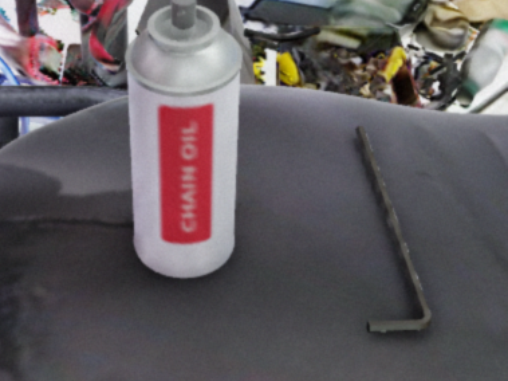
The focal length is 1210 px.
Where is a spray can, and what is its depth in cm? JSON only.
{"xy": [182, 243], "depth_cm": 59.0}
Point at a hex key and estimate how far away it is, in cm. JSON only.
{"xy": [418, 295], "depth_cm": 59.8}
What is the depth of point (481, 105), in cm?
200.3
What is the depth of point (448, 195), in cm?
67.9
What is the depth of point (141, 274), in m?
0.612
